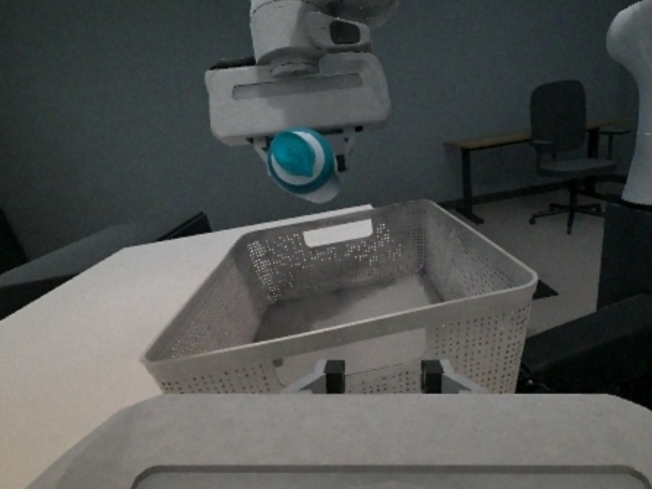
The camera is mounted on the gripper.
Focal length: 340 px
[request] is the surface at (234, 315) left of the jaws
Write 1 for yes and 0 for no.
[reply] 1
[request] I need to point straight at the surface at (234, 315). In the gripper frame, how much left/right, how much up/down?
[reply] To line the gripper up with the surface at (234, 315) in its own frame, it should move 17.6 cm left and 4.9 cm down.
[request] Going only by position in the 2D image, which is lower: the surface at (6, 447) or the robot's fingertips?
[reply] The surface at (6, 447) is lower in the 2D image.
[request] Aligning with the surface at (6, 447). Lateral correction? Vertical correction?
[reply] 38.1 cm left and 15.8 cm down.
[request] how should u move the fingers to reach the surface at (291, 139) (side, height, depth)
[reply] 7.4 cm left, 14.2 cm up and 11.9 cm forward from the fingertips.
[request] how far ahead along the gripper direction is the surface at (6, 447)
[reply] Around 13.4 cm forward.
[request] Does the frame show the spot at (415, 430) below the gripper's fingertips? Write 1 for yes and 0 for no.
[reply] 1.
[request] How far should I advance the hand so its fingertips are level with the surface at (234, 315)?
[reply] About 22.1 cm along the axis.
